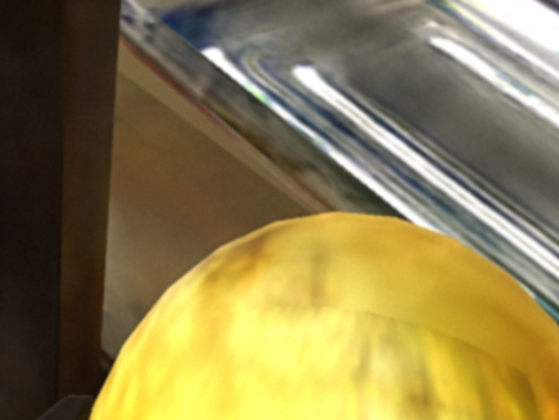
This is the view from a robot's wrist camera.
Query: I need to know which of the spot at pixel x=193, y=91 and the spot at pixel x=285, y=264 is farther from the camera. Format: JSON
Result: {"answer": "spot at pixel x=193, y=91"}
Query: Checking: how far is the spot at pixel x=210, y=284 from the spot at pixel x=193, y=91? [m] Format: JSON
Result: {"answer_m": 0.155}
Query: What distance separates the spot at pixel x=360, y=69 from the camera? [m] Format: JSON
Result: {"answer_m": 0.336}
Query: What's the camera's distance to the spot at pixel x=356, y=68? [m] Format: JSON
Result: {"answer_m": 0.337}
Query: Straight-line distance, the spot at pixel x=510, y=399 to the spot at pixel x=360, y=69? [m] Format: JSON
Result: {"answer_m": 0.254}
Query: From this vantage point, how far off is the spot at pixel x=470, y=160? [m] Format: JSON
Result: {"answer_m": 0.307}
